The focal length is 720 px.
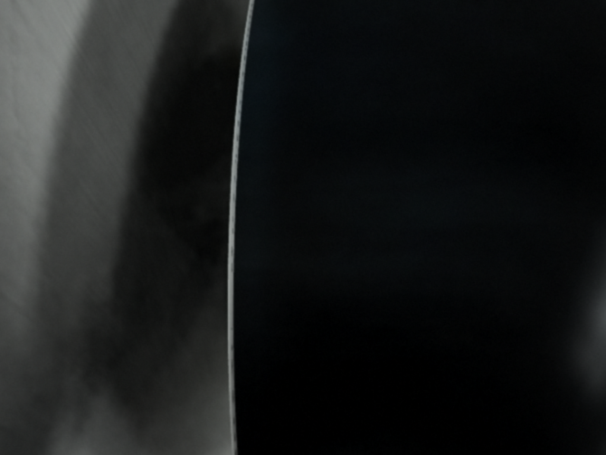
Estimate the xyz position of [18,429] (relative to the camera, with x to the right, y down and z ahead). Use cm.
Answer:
(-6.5, 4.6, 16.2)

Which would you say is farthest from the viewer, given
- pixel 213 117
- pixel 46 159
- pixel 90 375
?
pixel 213 117

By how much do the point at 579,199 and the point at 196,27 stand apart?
0.14m

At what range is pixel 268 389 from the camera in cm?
14.1

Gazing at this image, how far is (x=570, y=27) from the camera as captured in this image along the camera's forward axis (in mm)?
146

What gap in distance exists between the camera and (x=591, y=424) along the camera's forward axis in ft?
0.44

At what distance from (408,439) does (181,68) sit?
134 mm

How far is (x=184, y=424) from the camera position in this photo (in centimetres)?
26.2

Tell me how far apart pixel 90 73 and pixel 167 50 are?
0.138ft

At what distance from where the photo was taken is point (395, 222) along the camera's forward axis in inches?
5.42

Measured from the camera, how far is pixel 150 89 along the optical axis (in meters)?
0.20

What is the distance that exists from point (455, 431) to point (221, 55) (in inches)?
6.30

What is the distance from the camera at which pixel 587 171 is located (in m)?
0.14

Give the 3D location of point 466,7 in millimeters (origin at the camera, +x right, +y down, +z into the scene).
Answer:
(34, -46, 151)

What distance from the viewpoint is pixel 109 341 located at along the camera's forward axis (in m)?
0.20

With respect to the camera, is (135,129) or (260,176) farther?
(135,129)

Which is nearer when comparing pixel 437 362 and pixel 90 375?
pixel 437 362

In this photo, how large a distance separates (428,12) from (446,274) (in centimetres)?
5.7

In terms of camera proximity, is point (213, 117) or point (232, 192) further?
point (213, 117)

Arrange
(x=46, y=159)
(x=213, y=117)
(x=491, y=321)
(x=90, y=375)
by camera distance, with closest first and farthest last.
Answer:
(x=491, y=321), (x=46, y=159), (x=90, y=375), (x=213, y=117)

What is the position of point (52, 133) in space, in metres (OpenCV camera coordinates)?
(-0.056, -0.021, 0.160)

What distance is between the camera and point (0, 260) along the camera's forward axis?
14.8cm

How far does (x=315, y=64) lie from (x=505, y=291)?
5.9cm
